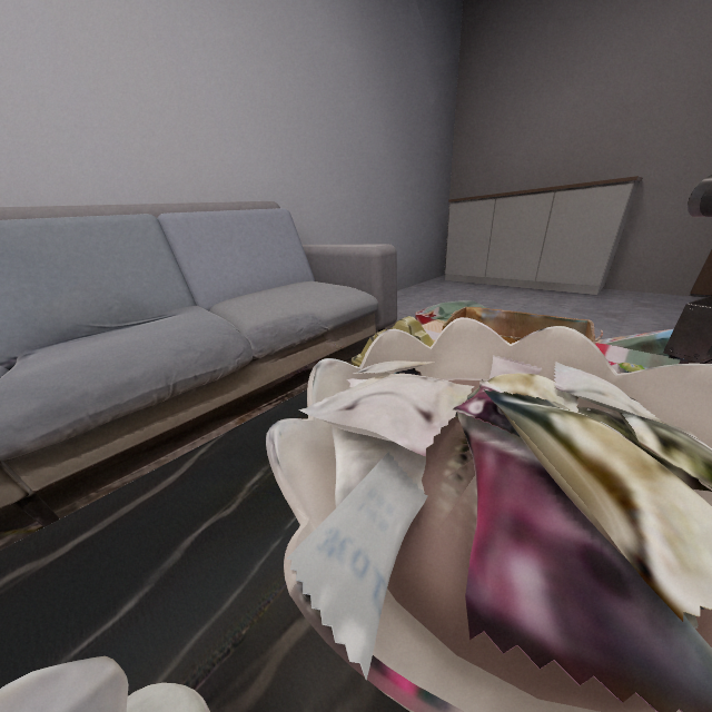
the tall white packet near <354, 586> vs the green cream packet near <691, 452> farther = green cream packet
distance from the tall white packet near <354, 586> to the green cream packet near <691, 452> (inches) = 5
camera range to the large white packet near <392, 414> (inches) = 4
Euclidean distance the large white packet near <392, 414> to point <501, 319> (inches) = 23
